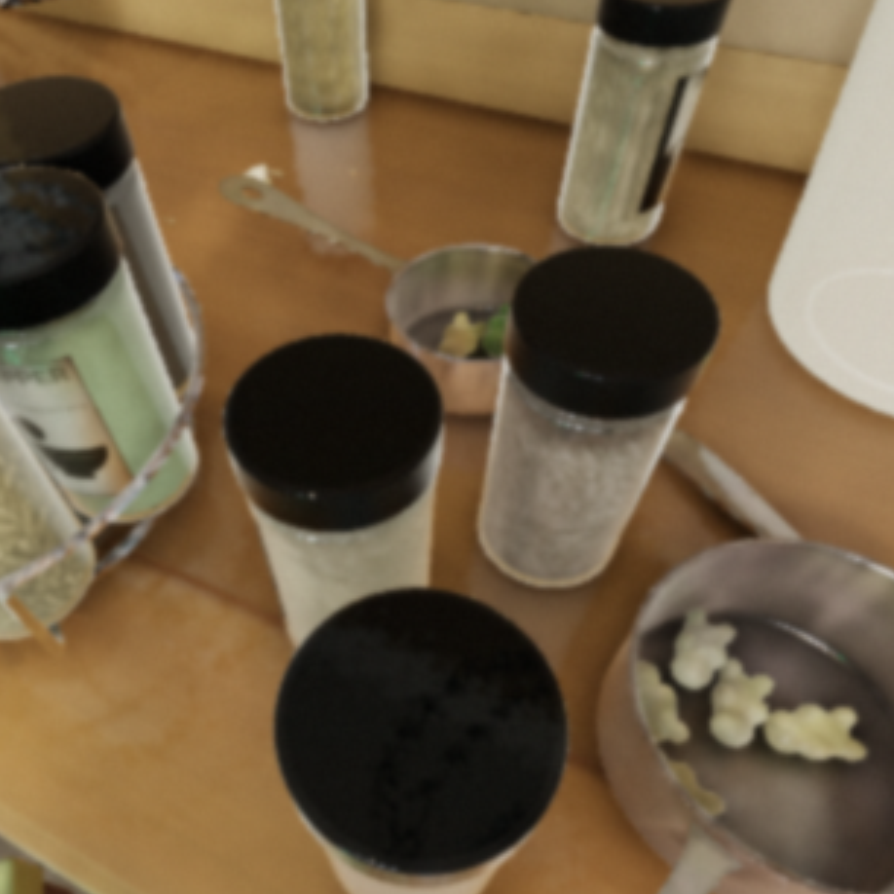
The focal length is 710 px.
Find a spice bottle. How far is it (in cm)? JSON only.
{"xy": [647, 83], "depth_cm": 25.3}
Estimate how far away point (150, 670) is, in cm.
21.1
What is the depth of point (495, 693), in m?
0.109
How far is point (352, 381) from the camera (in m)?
0.146
